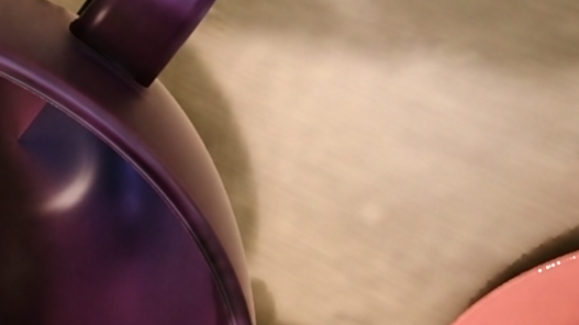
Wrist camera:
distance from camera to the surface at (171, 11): 9.9 centimetres.
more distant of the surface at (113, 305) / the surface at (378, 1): The surface at (378, 1).
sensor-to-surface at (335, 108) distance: 29.6 centimetres.
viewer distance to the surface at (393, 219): 30.2 centimetres.
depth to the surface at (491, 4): 26.5 centimetres.
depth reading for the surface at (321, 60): 29.3 centimetres.
